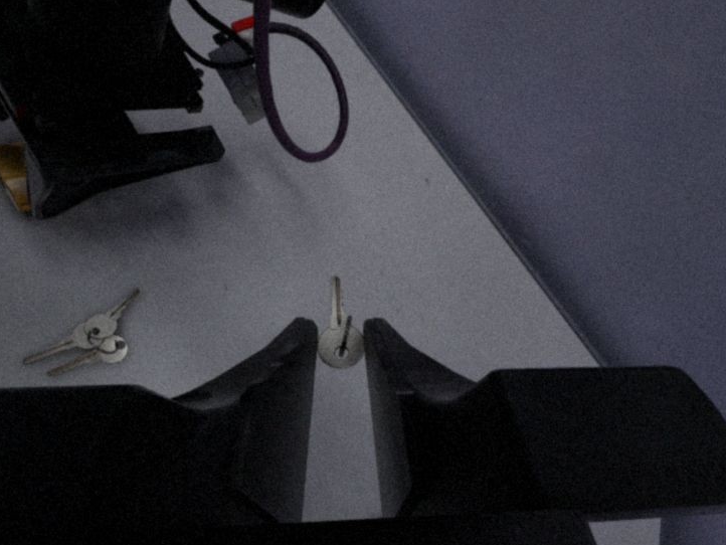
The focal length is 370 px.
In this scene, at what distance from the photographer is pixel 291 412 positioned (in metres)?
0.10

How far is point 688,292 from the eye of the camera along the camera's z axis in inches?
19.62

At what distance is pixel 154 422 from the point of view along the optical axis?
3.7 centimetres

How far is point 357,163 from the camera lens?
0.46m

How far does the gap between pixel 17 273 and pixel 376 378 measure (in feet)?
0.87

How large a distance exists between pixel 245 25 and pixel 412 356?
28.3 cm

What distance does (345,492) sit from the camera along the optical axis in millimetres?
299

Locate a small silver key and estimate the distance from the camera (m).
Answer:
(340, 337), 0.152 m

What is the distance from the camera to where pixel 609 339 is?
60.3cm

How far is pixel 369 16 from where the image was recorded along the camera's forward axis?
1.870 feet

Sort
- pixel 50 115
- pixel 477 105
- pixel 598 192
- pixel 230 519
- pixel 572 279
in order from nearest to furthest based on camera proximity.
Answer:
1. pixel 230 519
2. pixel 50 115
3. pixel 598 192
4. pixel 477 105
5. pixel 572 279

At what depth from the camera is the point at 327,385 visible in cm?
32.5

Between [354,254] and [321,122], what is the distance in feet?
0.59

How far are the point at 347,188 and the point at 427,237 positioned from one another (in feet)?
0.41

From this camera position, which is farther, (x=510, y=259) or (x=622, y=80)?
(x=510, y=259)

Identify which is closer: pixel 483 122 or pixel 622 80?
pixel 622 80

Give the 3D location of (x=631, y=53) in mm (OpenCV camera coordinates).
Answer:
(305, -248, 412)

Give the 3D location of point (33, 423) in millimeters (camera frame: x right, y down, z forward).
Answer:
(-27, 13, 31)
